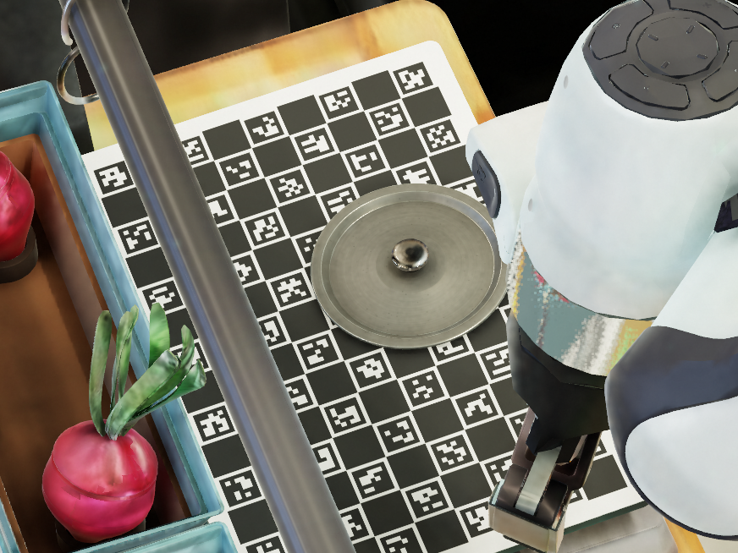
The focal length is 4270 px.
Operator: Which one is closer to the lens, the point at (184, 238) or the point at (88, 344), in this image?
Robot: the point at (184, 238)
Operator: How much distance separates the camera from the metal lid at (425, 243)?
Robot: 2.10 m
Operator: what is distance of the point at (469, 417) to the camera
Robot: 2.04 m
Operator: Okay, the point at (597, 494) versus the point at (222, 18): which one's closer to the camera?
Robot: the point at (597, 494)
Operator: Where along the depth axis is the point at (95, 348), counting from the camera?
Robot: 1.86 m
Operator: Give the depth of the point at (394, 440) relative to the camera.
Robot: 2.04 m
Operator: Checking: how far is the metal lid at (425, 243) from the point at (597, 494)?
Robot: 0.17 m
